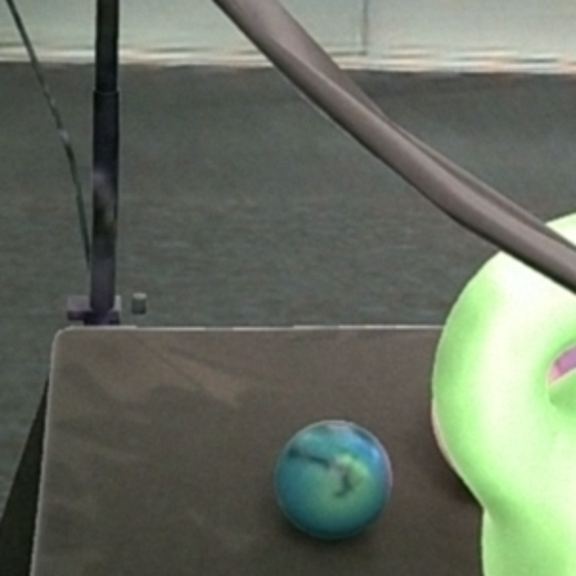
The estimated depth of the blue green ball near (330, 503) from the camera is 93.5 cm.
Side to side, the width of the blue green ball near (330, 503) is about 6.2 cm.
